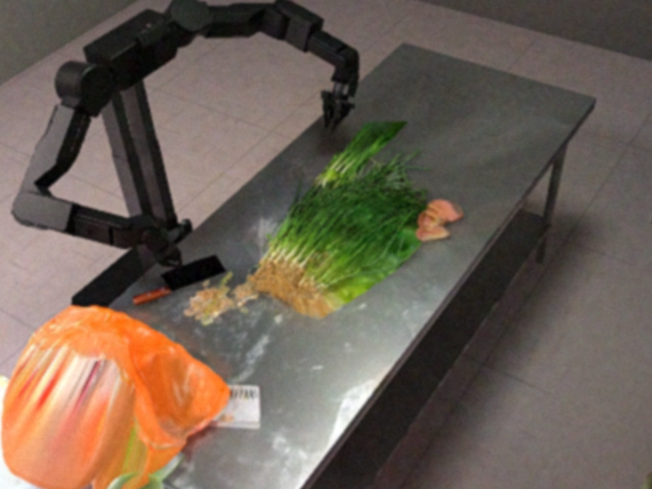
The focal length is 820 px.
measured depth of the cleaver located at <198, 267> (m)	2.4
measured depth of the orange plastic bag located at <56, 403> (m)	1.9
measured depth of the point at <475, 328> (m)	2.9
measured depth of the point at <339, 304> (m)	2.3
